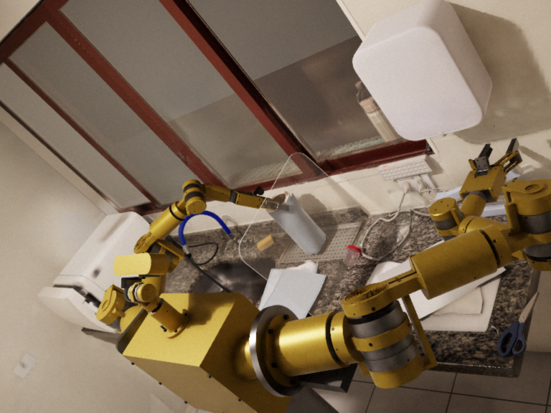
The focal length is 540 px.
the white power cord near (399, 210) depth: 1.84 m
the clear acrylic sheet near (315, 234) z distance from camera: 1.85 m
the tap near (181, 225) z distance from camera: 2.27 m
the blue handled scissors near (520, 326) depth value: 1.30 m
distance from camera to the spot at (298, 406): 1.30 m
